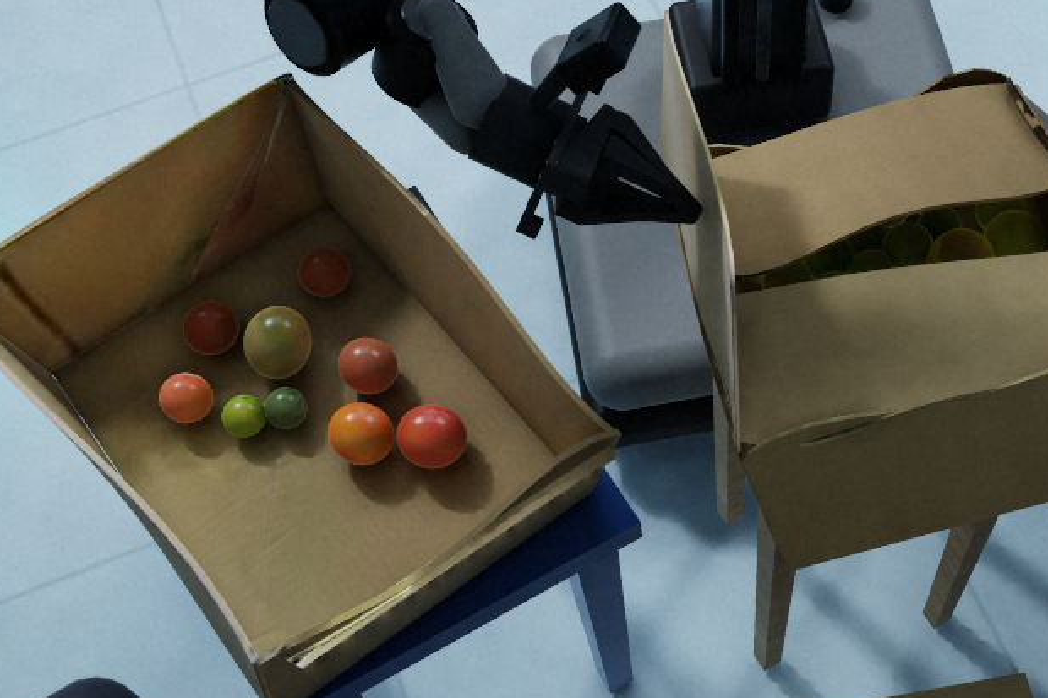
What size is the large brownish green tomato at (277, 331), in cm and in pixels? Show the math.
Real size: about 5.7 cm
Edge pixels: (277, 305), (277, 378)
Size in the image = 378 - 305 = 73 px
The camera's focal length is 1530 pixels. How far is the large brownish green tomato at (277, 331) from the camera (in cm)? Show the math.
Depth = focal length * real size / size in the image = 1530 * 5.7 / 73 = 119.5 cm
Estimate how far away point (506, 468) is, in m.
1.188
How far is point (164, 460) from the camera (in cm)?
120.1
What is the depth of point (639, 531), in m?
1.189
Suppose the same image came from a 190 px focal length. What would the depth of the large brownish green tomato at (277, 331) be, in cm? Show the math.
Depth = focal length * real size / size in the image = 190 * 5.7 / 73 = 14.8 cm
